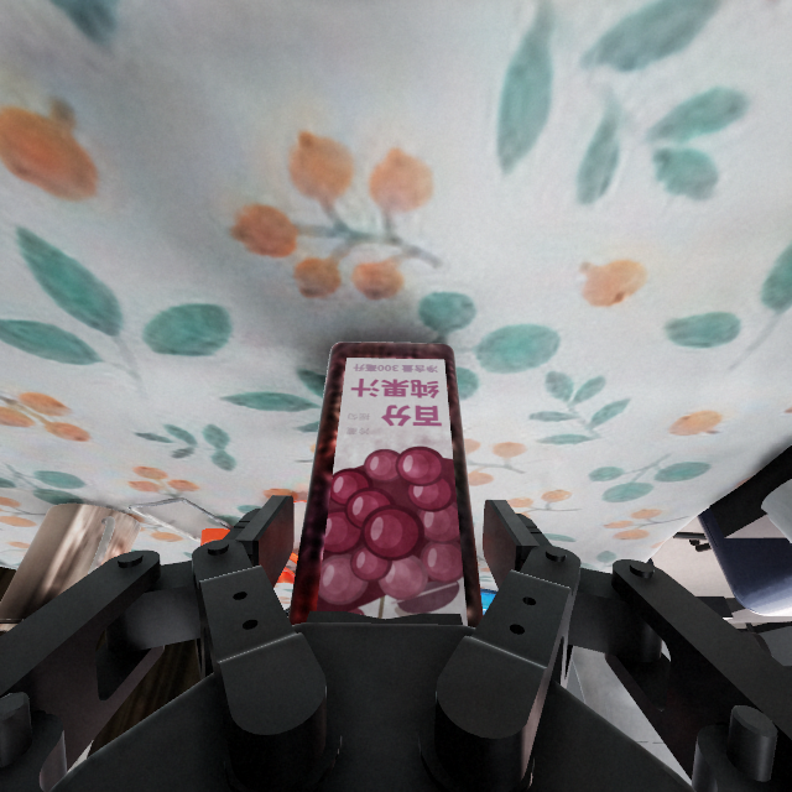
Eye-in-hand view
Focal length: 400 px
The side-to-side move that centers the gripper on point <159, 551> is 10 inches left.
The left/right displacement of point <444, 370> relative to the tool tip is 1 inch right.
The remaining forward travel before the fingers are even with point <159, 551> is 10 inches.
The sideways and vertical offset from the gripper's axis to point <592, 352> is 4 inches right and 2 inches up.
On the wrist cam picture, point <444, 370> is away from where the fingers aim, vertically, by 2 inches up.
